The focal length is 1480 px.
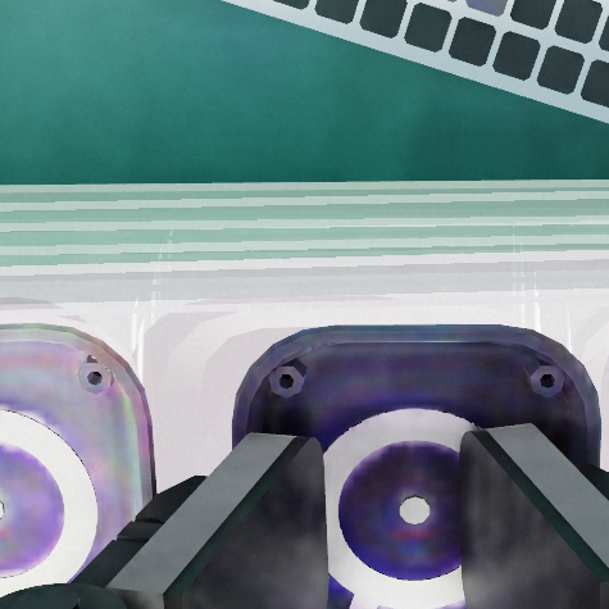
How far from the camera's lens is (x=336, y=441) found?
15.5cm

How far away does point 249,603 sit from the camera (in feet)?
0.440

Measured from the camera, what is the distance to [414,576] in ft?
0.525

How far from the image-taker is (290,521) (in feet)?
0.473

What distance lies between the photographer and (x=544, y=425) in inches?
6.06

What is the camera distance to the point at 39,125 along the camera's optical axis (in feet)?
0.630

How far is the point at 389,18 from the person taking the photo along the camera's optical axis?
18.3 centimetres

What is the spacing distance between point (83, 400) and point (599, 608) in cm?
6.2

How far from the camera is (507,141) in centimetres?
19.0

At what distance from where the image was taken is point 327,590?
15.8cm

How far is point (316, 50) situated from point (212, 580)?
0.084 m

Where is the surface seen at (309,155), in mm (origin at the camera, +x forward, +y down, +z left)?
(191, -19, -1)

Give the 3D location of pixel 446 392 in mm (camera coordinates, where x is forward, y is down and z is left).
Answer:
(153, 9, -15)

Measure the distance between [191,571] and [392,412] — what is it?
3.8 centimetres

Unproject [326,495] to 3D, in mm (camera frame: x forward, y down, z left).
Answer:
(157, 20, -2)
